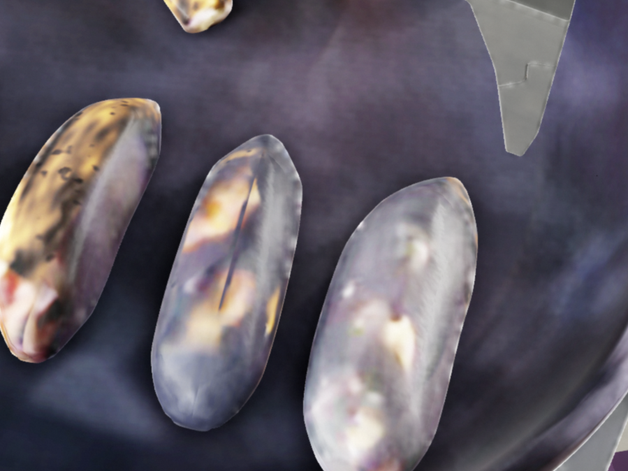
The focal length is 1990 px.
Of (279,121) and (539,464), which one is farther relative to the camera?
(279,121)

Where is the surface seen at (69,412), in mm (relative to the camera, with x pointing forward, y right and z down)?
(465, -57, 41)

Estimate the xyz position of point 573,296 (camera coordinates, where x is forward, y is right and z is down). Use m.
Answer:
(0.500, 0.065, 0.015)

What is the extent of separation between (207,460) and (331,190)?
87 millimetres

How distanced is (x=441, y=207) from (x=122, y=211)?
0.255 ft

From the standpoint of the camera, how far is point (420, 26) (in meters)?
0.550

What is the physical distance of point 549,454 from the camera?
45.6 cm

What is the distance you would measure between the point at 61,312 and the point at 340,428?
0.071 metres

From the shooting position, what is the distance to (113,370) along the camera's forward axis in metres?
0.473

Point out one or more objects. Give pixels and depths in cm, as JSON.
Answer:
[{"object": "elongated blotchy food", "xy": [230, 293], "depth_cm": 46.0}, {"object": "elongated grey food", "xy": [420, 271], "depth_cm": 47.0}, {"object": "elongated brown food", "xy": [31, 249], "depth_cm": 46.1}]

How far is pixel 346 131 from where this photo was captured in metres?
0.525

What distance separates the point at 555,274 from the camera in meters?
0.506

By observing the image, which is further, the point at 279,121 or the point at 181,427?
the point at 279,121

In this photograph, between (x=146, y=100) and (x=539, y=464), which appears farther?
(x=146, y=100)

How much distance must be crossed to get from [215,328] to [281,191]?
0.047 m

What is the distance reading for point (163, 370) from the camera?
45.7 centimetres

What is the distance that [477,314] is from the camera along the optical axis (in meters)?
0.496

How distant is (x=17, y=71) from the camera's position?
0.523 m
